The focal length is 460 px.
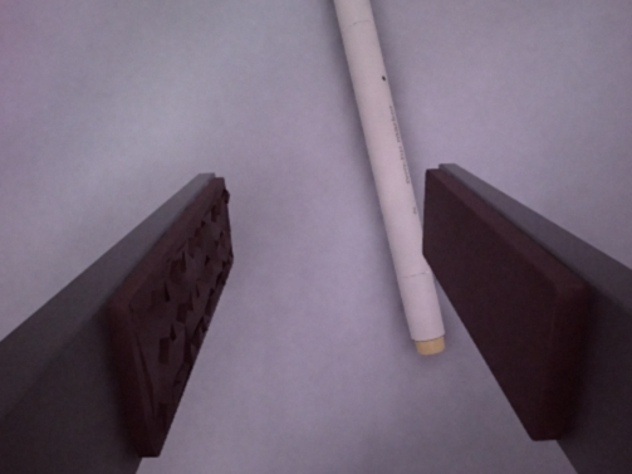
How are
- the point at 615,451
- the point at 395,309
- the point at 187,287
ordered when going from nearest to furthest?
the point at 615,451, the point at 187,287, the point at 395,309

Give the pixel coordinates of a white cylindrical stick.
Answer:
(372, 74)

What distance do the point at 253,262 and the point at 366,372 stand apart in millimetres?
58

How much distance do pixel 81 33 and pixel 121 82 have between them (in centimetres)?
2.4

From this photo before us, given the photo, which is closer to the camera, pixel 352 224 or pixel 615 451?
pixel 615 451

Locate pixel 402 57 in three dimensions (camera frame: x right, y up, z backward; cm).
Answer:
(3.2, 6.6, -16.7)

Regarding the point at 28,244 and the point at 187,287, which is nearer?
the point at 187,287

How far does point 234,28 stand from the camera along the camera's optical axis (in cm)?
16.8

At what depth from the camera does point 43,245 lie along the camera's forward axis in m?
0.170

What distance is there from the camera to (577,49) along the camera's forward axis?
16.5 centimetres

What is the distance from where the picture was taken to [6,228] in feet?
0.559

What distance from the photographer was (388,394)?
0.551 feet

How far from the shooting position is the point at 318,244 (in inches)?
6.61

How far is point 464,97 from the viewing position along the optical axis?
0.166m

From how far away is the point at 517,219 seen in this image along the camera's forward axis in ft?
0.198

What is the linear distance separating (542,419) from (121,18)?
18.4cm

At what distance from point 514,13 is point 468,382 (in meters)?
0.136

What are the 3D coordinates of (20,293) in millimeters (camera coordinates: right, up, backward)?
(-109, -21, -171)
